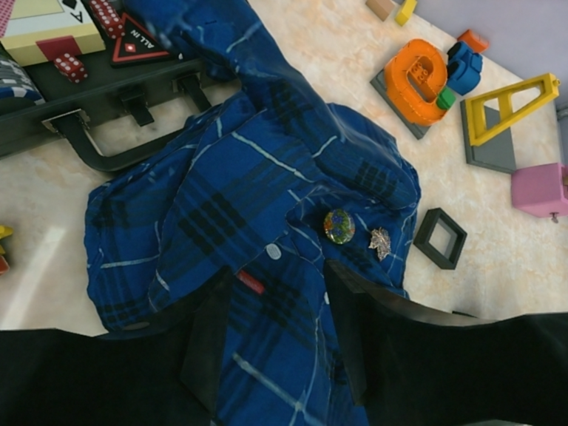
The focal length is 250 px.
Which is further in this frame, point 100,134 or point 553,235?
point 553,235

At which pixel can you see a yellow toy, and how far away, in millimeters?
[479,125], 443 millimeters

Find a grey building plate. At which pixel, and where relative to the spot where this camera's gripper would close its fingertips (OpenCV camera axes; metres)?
(480, 155), offset (0.361, -0.132, 0.308)

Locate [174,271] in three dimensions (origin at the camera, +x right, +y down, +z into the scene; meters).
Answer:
(-0.084, 0.044, 0.188)

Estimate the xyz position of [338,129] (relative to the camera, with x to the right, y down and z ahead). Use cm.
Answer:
(5.2, -8.0, 23.7)

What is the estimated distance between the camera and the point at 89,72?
0.744 feet

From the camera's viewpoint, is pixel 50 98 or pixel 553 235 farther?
pixel 553 235

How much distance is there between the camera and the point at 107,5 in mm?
226

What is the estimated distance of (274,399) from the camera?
18.1 centimetres

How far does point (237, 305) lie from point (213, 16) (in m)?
0.263

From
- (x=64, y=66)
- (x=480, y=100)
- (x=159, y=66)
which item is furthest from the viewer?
(x=480, y=100)

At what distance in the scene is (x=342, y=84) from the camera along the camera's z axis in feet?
1.246

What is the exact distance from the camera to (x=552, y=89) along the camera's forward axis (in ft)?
1.154

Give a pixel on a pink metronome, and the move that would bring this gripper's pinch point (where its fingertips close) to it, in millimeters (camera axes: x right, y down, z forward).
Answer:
(529, 197), offset (465, -57, 321)

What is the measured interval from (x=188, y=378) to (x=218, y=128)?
0.603 feet

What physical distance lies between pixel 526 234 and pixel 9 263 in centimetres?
76.5

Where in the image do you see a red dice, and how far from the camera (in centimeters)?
(106, 22), 21.8 centimeters

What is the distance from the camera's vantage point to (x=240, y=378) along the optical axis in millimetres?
183

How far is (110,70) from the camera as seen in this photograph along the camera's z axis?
0.765ft

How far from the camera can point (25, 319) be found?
210 mm

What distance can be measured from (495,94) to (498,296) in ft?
1.148
